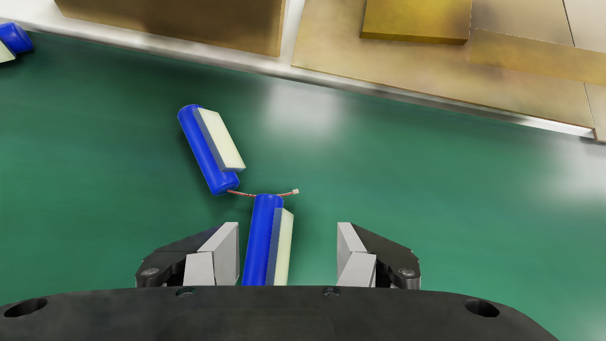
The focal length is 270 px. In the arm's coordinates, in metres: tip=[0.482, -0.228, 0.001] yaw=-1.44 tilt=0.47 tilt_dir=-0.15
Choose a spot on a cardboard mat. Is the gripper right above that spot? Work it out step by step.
Cardboard mat: pixel (453, 74)
Spot straight below the gripper: (283, 252)
Gap right in the picture ~ 0.152 m
Gap up in the picture ~ 0.157 m
Picture right, in the arm's axes = (cos(yaw), sin(yaw)) = (cos(-1.44), sin(-1.44)) = (0.130, -0.991)
Picture up, in the arm's axes = (-sin(yaw), cos(yaw)) = (0.991, 0.130)
Move = gap right * picture right + gap up * picture up = 0.152 * (0.130, -0.991) + 0.157 * (0.991, 0.130) = (0.175, -0.130) m
New position = tip + move = (0.482, -0.228) + (0.175, -0.130) = (0.657, -0.358) m
Distance to move = sqrt(0.175**2 + (-0.130)**2) = 0.218 m
Lined up (within 0.02 m)? 0.218 >= 0.02, so no
